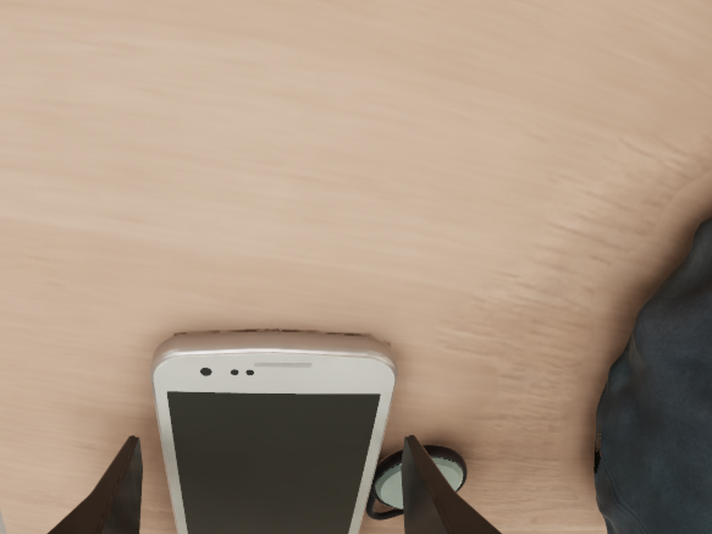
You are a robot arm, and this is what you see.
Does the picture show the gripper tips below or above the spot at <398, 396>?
The gripper tips appear below the spot at <398, 396> in the picture.
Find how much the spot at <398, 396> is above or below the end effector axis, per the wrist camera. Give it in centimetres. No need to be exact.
1 centimeter up in the tool frame.
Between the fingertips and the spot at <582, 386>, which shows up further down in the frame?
The fingertips are further down in the frame.
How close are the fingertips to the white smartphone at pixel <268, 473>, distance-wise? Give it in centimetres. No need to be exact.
I estimate 2 centimeters.
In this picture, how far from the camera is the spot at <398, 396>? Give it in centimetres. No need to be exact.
Its depth is about 18 centimeters.
